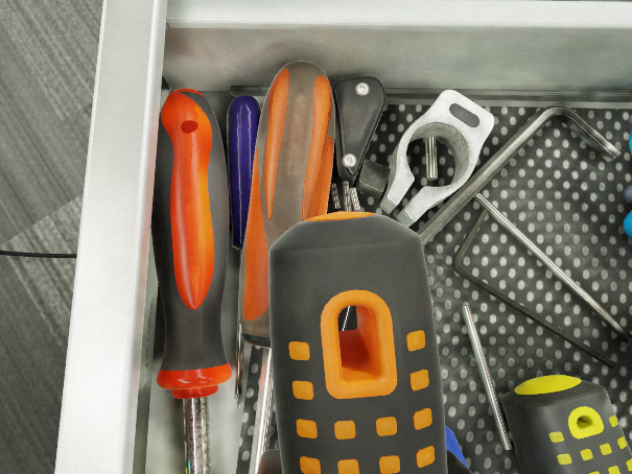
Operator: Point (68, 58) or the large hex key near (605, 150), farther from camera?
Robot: point (68, 58)
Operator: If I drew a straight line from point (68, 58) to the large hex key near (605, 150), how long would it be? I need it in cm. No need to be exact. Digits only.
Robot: 114
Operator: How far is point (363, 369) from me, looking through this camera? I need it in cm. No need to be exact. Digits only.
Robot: 7
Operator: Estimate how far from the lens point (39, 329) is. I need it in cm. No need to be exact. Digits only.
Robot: 88
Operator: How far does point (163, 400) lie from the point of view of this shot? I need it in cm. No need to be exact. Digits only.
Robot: 16
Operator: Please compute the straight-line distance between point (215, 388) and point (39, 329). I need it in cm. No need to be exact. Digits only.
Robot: 92
